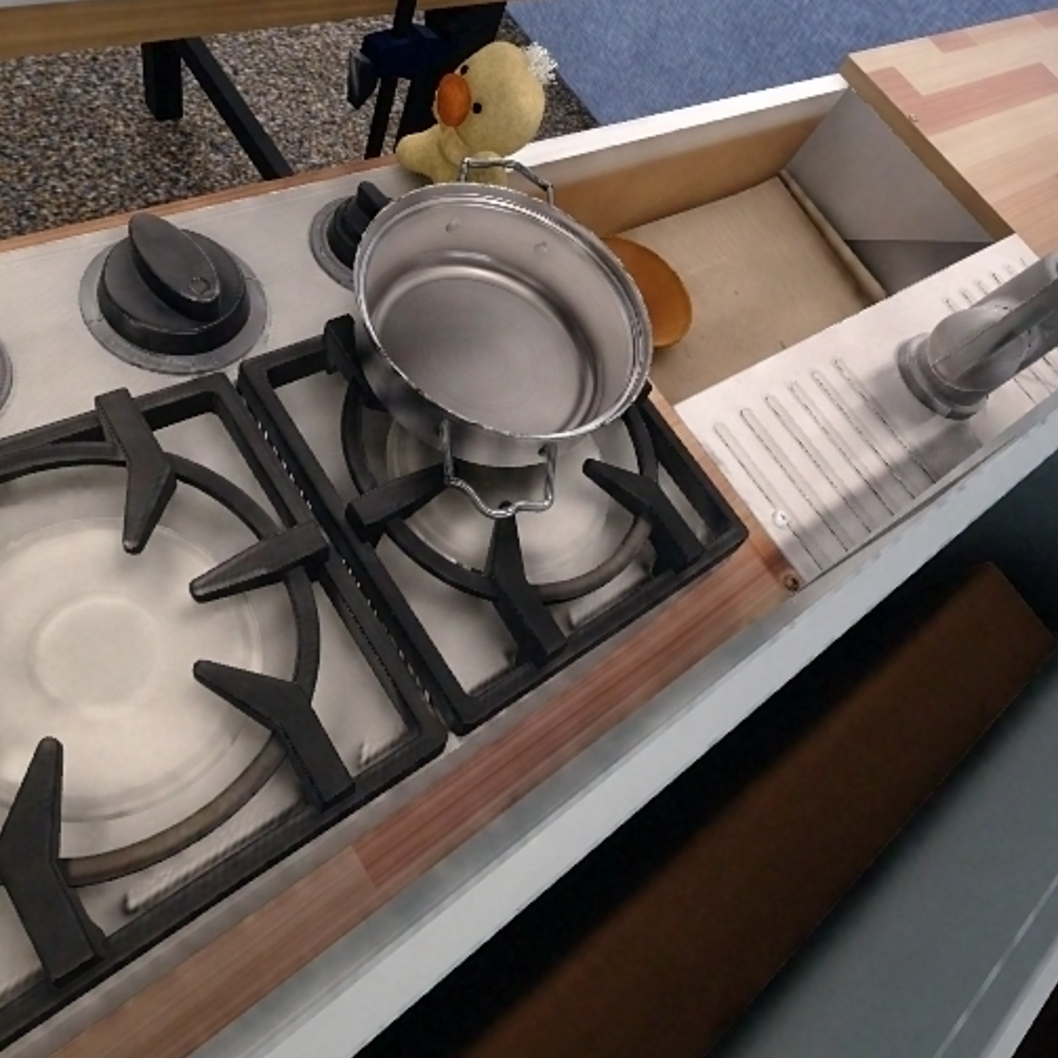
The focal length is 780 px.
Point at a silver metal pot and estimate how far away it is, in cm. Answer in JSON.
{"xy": [476, 343], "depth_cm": 26.9}
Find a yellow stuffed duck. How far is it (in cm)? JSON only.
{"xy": [489, 95], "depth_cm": 27.7}
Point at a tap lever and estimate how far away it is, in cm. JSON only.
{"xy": [972, 335], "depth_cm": 33.2}
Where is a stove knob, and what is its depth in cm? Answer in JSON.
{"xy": [165, 282], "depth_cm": 24.1}
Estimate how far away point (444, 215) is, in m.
0.261
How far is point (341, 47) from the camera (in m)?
1.173
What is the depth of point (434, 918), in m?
0.067
